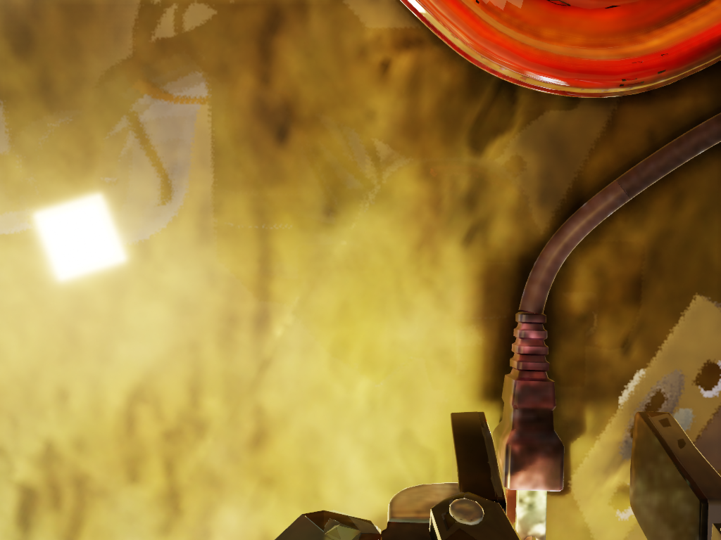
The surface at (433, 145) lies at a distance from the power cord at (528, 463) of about 73 mm.
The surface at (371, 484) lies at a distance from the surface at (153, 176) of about 92 mm.
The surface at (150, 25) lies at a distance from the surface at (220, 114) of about 24 mm.
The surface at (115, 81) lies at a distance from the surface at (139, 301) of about 51 mm.
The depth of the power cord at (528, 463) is 177 mm.
